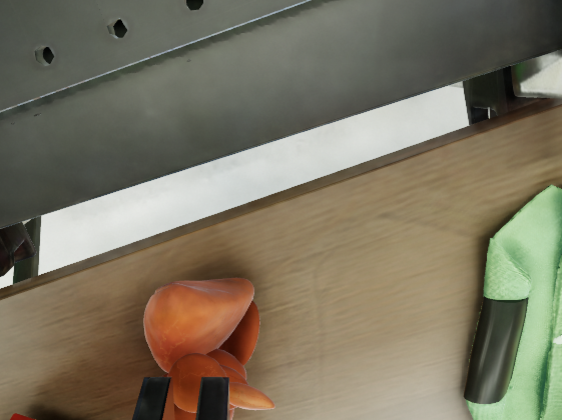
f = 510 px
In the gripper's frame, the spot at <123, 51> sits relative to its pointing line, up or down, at 9.2 cm up.
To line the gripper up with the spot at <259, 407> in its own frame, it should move 2.1 cm right and 1.8 cm down.
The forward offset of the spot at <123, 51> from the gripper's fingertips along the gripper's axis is 5.5 cm.
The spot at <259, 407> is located 3.5 cm from the end effector's fingertips.
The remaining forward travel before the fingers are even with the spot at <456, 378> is 7.4 cm.
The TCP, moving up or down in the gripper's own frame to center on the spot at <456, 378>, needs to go 4.5 cm down.
